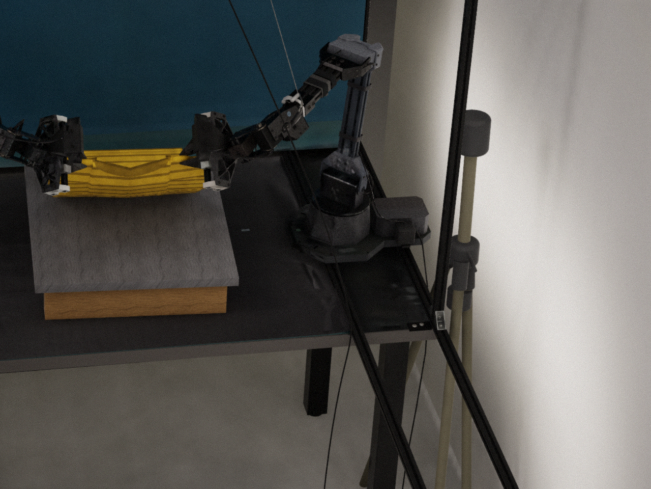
camera depth of the surface at (x=219, y=249) - 4.58 meters
the surface at (x=219, y=249) → the surface at (x=271, y=331) length - 0.21 meters
measured depth of the surface at (x=325, y=184) - 4.72 meters
the surface at (x=303, y=207) camera distance - 4.84 meters
the surface at (x=13, y=269) range from camera - 4.65 meters
camera-to-surface at (x=264, y=136) distance - 4.34 meters
